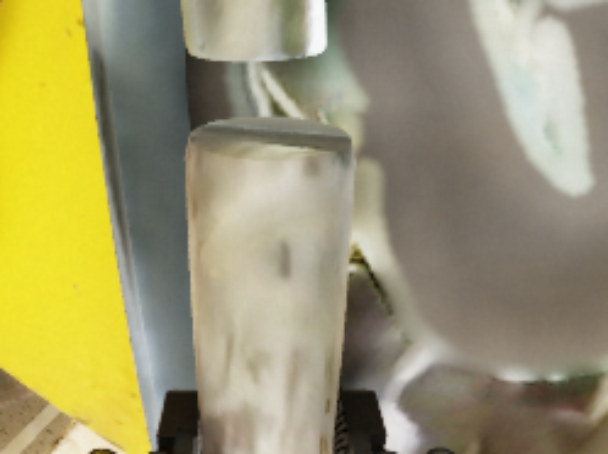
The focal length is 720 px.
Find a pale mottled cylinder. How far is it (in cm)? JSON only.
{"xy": [245, 250], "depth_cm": 13.0}
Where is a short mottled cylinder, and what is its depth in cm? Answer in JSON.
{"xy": [267, 3], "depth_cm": 12.8}
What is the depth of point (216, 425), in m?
0.149
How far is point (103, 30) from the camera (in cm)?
15.4
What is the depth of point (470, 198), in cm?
16.8
